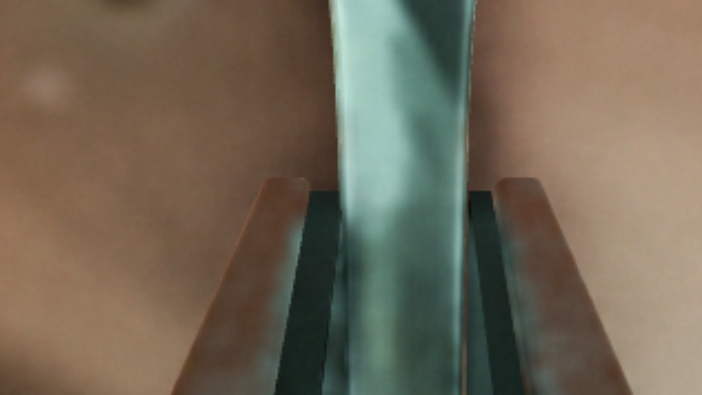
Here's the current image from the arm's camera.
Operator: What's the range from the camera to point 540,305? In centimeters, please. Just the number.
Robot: 11
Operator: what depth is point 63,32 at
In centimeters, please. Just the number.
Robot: 14
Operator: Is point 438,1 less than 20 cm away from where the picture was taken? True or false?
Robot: True
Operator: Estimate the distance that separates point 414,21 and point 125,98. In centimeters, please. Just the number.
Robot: 3
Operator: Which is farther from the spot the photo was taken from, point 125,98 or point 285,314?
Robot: point 125,98
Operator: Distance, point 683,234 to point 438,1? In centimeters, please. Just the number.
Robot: 4
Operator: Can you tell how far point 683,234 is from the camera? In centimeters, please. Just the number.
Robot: 15
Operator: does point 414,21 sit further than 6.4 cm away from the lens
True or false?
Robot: True
